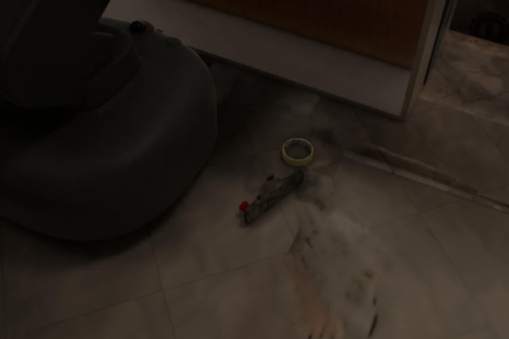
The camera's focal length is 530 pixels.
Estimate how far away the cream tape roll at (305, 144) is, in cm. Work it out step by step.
Actual size ≈ 8.1 cm
Edge pixels: (282, 152), (313, 152)
Size in the image = 313 − 282 = 31 px
Depth = focal length × actual size / size in the image = 530 × 8.1 / 31 = 138.5 cm
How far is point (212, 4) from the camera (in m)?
1.800
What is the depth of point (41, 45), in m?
0.927
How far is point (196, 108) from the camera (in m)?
1.183
